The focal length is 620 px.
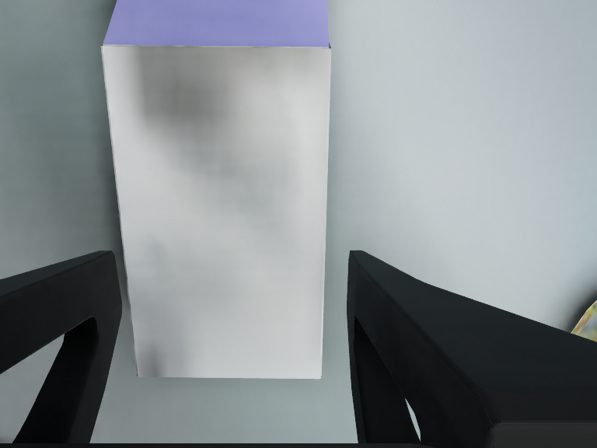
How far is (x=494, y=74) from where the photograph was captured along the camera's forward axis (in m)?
0.172

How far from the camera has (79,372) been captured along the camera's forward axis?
0.105m

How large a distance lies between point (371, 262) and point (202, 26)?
0.240 feet

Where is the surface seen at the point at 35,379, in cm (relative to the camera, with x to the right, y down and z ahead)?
(-8.8, 5.2, 20.6)

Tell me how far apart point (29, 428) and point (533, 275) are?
0.495 ft

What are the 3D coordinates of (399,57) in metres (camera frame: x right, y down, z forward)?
(0.028, -0.046, 0.171)

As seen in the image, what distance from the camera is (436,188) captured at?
0.602ft

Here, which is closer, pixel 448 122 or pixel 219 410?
pixel 448 122

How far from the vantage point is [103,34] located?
0.555 ft

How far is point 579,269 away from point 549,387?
162 millimetres

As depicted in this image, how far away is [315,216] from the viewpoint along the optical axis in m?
0.153

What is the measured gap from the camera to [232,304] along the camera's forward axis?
6.42 inches

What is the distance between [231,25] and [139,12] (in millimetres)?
22

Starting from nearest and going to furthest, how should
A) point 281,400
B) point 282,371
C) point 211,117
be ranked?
point 211,117
point 282,371
point 281,400

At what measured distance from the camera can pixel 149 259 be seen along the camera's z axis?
0.158m

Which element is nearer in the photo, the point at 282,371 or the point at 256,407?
the point at 282,371

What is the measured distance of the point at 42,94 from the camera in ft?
0.573

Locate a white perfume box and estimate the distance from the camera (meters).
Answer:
(218,213), 0.153 meters
